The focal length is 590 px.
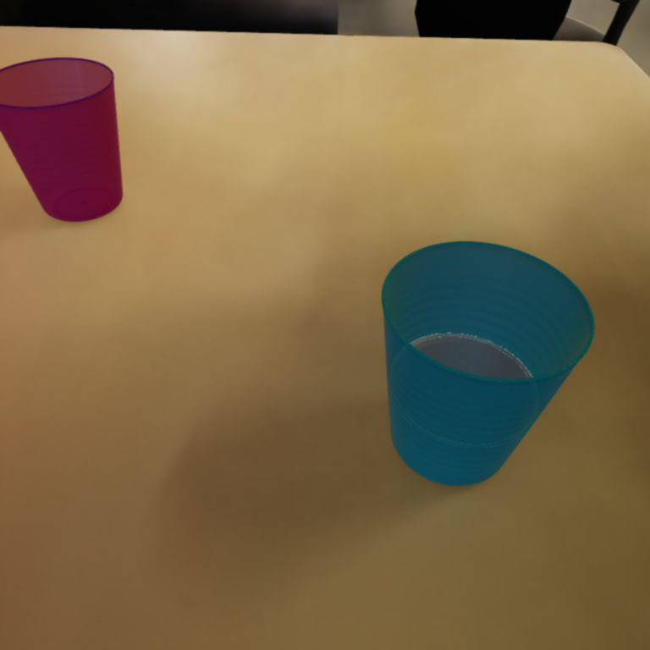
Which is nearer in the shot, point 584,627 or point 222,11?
point 584,627

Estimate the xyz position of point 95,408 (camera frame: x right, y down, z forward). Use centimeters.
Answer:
(-10.8, 3.9, 27.7)

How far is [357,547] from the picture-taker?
0.758ft

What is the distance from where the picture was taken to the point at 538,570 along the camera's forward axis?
0.742ft

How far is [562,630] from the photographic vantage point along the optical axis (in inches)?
8.28

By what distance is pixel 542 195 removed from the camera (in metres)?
0.425

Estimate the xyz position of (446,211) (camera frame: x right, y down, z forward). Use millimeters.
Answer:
(84, -79, 407)

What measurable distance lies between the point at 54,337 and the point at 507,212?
0.297 meters

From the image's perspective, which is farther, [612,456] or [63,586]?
[612,456]

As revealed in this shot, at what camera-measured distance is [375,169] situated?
17.58 inches

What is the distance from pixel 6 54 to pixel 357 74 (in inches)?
14.09

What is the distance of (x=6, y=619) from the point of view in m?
0.209

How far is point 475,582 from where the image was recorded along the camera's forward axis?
0.728 feet

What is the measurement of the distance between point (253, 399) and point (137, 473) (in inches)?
2.43

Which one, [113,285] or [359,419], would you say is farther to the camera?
[113,285]

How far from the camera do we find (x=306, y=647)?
0.204 m

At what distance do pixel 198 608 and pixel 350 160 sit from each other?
1.118 ft
